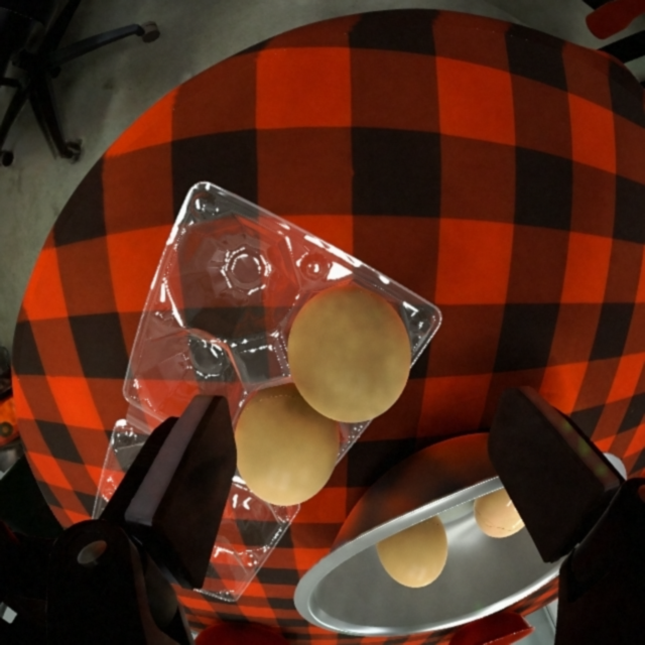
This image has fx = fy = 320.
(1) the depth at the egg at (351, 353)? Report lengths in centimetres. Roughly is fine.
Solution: 9
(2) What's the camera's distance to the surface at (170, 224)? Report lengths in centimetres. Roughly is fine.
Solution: 13
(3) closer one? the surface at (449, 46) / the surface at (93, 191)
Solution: surface at (449, 46)
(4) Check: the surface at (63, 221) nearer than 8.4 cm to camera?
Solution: no
